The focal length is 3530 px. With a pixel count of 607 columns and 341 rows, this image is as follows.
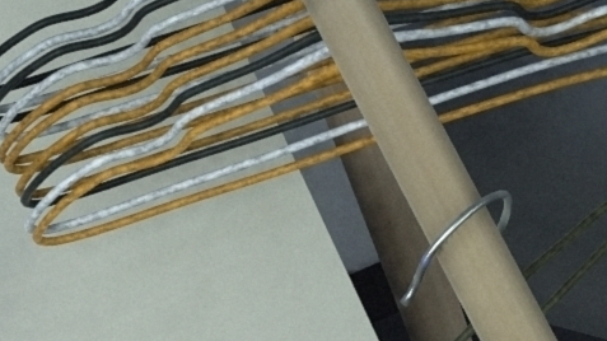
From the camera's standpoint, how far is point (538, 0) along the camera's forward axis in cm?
145.1

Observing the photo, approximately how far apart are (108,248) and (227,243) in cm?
5.6

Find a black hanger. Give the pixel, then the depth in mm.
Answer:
(155,118), 1453 mm

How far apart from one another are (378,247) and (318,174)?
38.6cm

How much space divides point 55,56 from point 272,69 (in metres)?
0.623

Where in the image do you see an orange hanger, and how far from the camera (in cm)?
(295, 87), 141.0 cm

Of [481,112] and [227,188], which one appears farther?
[481,112]

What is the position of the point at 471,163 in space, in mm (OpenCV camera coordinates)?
(105, -4, 2203)

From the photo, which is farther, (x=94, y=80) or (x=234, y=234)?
(x=234, y=234)

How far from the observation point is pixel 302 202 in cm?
164.5

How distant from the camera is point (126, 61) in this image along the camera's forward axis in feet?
5.527

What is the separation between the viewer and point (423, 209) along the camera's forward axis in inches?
50.61

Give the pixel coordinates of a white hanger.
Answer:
(68, 182)

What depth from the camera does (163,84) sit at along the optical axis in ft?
5.503

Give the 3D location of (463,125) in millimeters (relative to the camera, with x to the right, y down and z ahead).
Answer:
(97, -27, 2150)

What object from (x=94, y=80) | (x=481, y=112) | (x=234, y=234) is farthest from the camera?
(x=481, y=112)

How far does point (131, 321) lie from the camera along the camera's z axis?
1.632 m

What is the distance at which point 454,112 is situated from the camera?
58.40 inches

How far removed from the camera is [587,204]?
2198 mm

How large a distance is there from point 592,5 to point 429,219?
0.661m
